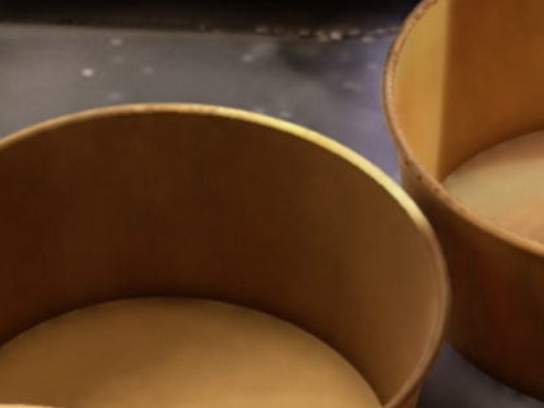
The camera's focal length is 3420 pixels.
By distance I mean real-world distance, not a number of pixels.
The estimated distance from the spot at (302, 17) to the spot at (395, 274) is 16.7 cm.
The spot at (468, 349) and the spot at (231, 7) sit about 16.8 cm from each other.
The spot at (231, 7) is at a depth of 103.3 cm.
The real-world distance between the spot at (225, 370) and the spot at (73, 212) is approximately 5.9 cm.
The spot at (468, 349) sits 91.4 cm from the camera.
